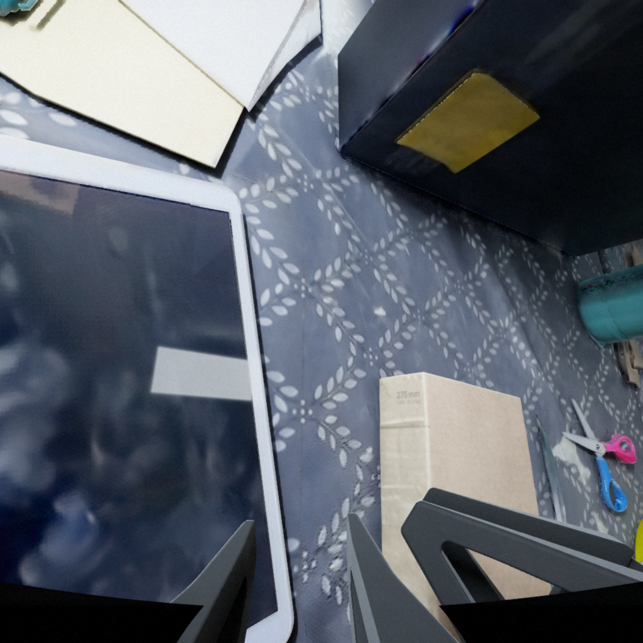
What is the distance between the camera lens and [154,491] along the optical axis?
162mm

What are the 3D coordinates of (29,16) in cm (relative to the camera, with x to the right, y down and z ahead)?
(-14.7, -15.4, 18.4)

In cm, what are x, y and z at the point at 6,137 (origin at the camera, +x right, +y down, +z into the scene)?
(-14.0, -8.1, 16.2)

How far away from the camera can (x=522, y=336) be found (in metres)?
0.407

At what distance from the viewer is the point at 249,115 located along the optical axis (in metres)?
0.260

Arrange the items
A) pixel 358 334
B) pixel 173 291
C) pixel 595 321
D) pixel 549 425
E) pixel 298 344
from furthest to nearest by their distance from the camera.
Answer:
pixel 595 321 > pixel 549 425 > pixel 358 334 > pixel 298 344 > pixel 173 291

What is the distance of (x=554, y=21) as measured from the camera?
0.204 meters

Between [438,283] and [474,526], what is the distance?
0.839ft

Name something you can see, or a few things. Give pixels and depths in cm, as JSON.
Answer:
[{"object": "cream paper folder", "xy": [122, 79], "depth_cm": 20.4}, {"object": "yellow note", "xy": [480, 110], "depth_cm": 25.8}]

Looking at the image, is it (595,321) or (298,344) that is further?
(595,321)

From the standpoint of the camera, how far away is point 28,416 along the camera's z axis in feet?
0.470

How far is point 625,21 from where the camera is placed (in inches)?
8.05

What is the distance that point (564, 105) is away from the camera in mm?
260

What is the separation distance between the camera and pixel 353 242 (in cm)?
29.7

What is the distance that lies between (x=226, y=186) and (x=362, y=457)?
19.8 centimetres

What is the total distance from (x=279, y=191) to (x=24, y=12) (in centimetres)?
15.5

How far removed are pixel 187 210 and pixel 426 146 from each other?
0.652 feet

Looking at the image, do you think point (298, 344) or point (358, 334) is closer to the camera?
point (298, 344)
